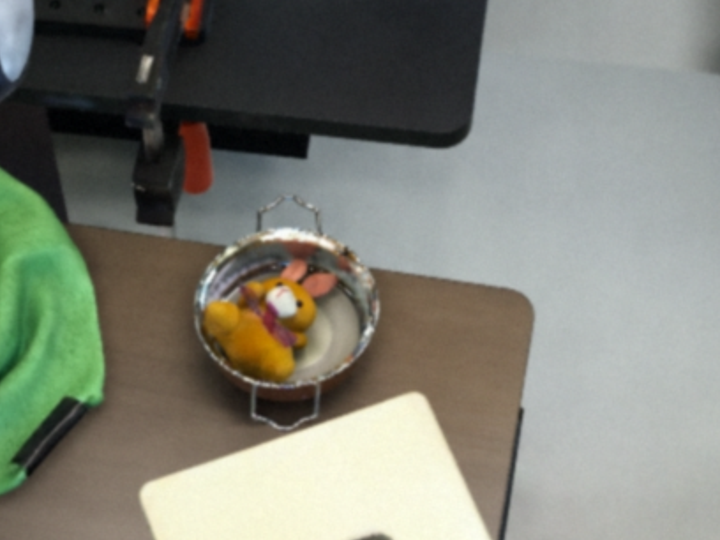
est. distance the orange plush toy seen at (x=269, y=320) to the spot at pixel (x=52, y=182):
0.4 meters
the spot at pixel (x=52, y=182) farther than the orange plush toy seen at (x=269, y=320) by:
0.3 meters
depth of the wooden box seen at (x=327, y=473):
1.2 meters
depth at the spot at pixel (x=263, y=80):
1.4 meters
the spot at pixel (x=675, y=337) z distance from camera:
2.1 meters
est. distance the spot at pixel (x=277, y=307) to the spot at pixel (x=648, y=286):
0.9 meters
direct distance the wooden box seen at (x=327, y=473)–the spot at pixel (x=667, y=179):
1.1 meters
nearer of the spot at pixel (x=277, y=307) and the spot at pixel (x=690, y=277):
The spot at pixel (x=277, y=307)
